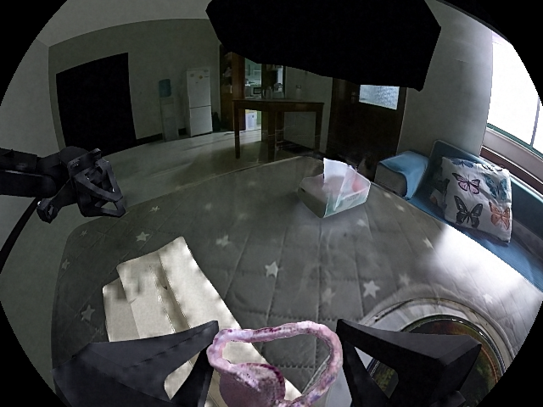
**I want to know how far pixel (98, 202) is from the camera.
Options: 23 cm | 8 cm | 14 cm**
23 cm

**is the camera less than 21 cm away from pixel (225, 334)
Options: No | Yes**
Yes

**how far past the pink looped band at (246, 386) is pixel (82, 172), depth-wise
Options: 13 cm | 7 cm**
13 cm

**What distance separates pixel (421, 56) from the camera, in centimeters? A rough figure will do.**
1 cm

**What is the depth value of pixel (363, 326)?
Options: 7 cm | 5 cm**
7 cm

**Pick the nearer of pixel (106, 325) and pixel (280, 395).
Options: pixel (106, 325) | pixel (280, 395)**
pixel (280, 395)

